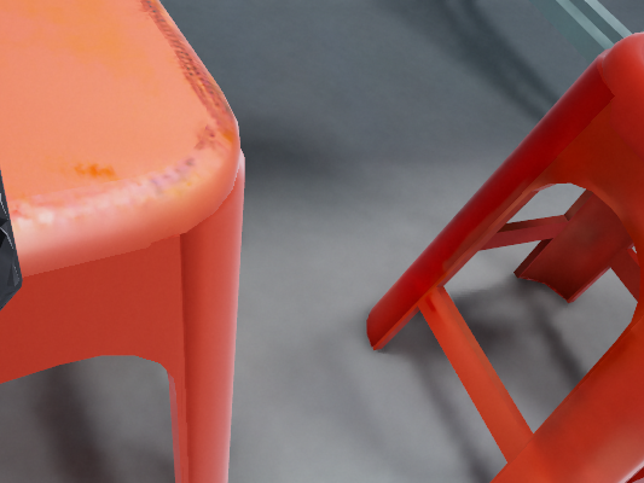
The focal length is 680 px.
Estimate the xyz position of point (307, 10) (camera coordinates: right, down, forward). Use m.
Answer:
(-0.030, -0.484, 1.426)

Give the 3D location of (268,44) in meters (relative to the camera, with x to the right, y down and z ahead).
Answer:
(-0.101, -0.376, 1.300)

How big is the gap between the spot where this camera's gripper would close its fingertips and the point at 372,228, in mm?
958

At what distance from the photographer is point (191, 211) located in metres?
0.34

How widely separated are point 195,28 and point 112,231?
1.04 m

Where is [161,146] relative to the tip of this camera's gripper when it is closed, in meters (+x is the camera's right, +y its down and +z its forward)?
(-0.082, -0.043, 0.251)

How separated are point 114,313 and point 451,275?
488mm

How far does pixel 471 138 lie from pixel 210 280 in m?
0.99

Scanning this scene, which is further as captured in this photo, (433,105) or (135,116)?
(433,105)

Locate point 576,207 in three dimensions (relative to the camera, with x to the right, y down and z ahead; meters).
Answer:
(0.346, -0.047, 0.917)

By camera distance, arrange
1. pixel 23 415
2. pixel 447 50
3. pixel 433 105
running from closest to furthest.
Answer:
pixel 23 415, pixel 433 105, pixel 447 50

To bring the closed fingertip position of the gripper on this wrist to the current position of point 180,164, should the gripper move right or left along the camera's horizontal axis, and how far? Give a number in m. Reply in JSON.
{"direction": "left", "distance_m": 0.072}

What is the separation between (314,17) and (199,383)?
112.0 centimetres

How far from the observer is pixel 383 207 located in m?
1.08

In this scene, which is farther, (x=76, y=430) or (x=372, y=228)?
(x=372, y=228)

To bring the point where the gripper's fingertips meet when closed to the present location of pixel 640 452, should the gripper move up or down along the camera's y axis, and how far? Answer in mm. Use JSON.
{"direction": "down", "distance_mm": 198}

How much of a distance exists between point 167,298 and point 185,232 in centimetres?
4.4

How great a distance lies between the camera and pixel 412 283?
0.82 meters

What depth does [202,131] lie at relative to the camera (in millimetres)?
357

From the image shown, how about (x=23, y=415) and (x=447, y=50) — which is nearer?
(x=23, y=415)

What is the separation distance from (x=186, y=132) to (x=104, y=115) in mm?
41

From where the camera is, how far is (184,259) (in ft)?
1.16

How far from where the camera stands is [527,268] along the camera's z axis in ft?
3.42

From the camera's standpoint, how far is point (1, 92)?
334 millimetres

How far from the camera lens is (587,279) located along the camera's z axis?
3.307ft

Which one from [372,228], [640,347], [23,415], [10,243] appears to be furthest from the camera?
[372,228]

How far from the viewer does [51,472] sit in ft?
2.24
